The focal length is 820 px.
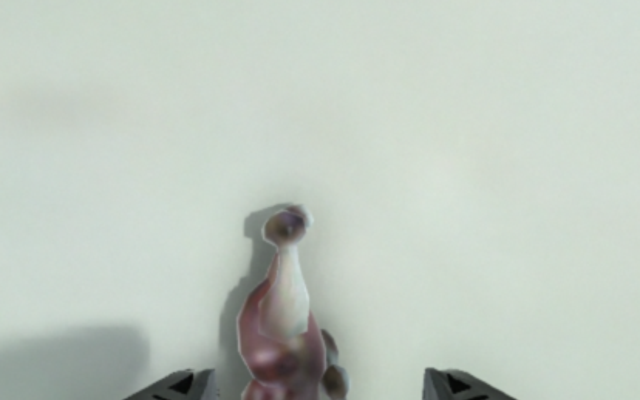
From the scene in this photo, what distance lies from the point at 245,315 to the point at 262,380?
0.038 ft

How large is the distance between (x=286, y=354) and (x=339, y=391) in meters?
0.012

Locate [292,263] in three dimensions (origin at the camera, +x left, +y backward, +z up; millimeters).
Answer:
(4, -133, -10)

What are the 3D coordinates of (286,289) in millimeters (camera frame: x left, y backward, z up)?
(5, -132, -15)

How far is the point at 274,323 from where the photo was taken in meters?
0.134

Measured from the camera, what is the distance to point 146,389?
0.108 meters

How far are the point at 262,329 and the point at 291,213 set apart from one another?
2.0cm

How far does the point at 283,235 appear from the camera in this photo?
0.435 feet

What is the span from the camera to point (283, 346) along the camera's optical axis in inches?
5.33

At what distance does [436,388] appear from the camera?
0.108 m

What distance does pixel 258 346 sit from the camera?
0.446 ft

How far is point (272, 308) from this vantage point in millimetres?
133

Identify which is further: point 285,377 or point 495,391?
point 285,377

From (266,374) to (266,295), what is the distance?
0.045 ft

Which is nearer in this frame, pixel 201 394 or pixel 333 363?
pixel 201 394

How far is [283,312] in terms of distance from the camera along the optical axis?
0.132 m

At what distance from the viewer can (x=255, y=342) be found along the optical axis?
5.35 inches

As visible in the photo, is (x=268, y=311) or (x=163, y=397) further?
(x=268, y=311)

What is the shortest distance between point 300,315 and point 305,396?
0.050ft

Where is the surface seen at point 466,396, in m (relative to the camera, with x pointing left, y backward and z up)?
(-0.019, -0.106, -0.025)

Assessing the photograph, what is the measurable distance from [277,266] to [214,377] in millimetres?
26
